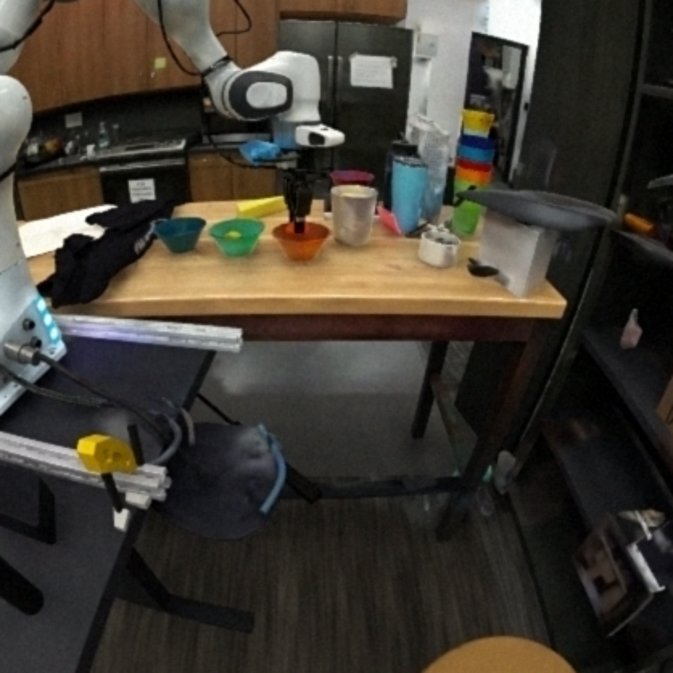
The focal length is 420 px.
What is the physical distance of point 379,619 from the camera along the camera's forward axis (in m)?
1.129

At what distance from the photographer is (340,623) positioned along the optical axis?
3.641 feet

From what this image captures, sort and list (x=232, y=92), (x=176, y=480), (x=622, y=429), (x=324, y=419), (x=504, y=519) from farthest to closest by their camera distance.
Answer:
1. (x=324, y=419)
2. (x=504, y=519)
3. (x=622, y=429)
4. (x=232, y=92)
5. (x=176, y=480)

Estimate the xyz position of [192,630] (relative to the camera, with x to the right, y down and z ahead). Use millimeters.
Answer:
(-451, 926, 1036)

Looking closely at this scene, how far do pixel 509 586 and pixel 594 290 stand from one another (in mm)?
1043

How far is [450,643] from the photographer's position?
1.053 meters

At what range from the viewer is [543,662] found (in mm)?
482

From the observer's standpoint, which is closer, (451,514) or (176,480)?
(176,480)

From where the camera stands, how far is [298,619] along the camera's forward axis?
1115mm

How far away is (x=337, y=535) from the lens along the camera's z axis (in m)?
1.390

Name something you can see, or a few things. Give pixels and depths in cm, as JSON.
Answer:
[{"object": "light blue tumbler", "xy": [412, 177], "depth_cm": 93.1}, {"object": "black shirt", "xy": [71, 279], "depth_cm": 71.8}, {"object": "beige cup", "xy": [345, 221], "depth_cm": 87.9}, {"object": "green bowl", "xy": [240, 245], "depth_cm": 82.6}]

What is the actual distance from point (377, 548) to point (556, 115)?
1570mm

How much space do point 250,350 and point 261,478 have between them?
1836mm

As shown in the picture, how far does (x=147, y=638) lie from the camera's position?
3.224ft

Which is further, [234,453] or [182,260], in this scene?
[182,260]

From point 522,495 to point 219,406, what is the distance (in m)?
1.404

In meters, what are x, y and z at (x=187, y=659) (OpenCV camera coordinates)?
(-0.450, 0.984, 0.951)

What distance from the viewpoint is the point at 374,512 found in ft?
4.854
